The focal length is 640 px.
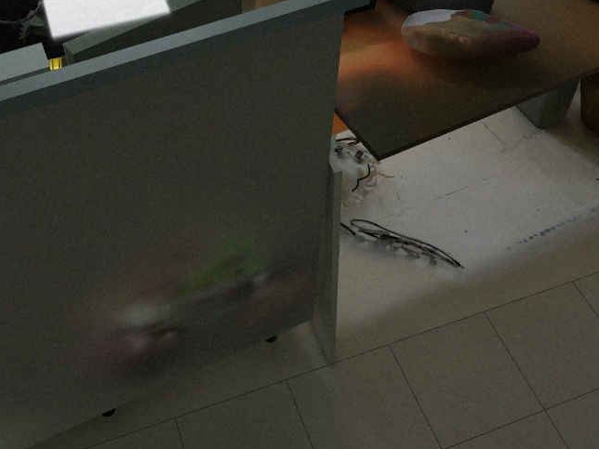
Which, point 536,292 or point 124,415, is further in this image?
point 536,292

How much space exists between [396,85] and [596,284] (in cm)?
105.8

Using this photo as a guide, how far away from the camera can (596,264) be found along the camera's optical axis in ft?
6.395

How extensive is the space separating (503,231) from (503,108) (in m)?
0.856

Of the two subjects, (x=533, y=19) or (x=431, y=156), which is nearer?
(x=533, y=19)

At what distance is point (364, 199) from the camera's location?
6.718 ft

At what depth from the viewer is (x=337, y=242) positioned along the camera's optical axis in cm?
128.5

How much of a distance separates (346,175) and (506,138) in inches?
23.45

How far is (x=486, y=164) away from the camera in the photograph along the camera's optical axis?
216.2 cm

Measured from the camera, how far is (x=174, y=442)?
1.573 m

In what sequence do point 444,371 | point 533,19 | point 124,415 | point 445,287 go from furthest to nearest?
point 445,287, point 444,371, point 124,415, point 533,19

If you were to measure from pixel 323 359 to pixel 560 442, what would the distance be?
2.047 ft

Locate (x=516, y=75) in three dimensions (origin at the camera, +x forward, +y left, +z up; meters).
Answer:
(1.261, -0.425, 0.292)

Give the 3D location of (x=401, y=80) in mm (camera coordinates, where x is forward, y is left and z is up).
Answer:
(1243, -198, 281)

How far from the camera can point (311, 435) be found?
1.604 m

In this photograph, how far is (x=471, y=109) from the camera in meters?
1.203

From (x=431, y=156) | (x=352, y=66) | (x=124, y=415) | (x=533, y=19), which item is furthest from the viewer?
(x=431, y=156)

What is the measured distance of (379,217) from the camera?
6.587 feet

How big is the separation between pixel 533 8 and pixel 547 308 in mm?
869

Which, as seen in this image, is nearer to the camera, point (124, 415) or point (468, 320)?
point (124, 415)

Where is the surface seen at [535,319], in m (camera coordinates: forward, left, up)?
(1.830, -0.665, -0.267)

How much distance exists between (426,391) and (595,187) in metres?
0.957

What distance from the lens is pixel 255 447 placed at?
5.178 ft
